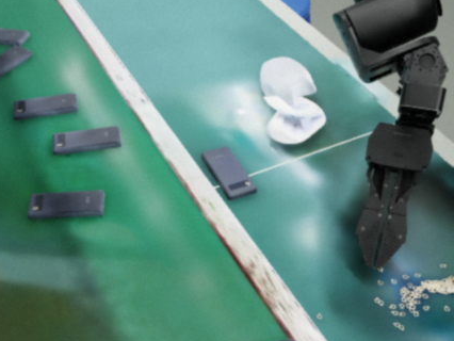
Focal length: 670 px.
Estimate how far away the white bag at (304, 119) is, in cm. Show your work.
Physical size ≈ 9.4 cm
Opposite edges: (270, 119), (325, 119)
Apparent size = 325 − 270 = 55 px
Distance from the camera = focal length × physical size / apparent size = 670 × 9.4 / 55 = 114.5 cm
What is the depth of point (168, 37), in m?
1.36
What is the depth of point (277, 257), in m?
0.93
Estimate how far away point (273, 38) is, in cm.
134.2
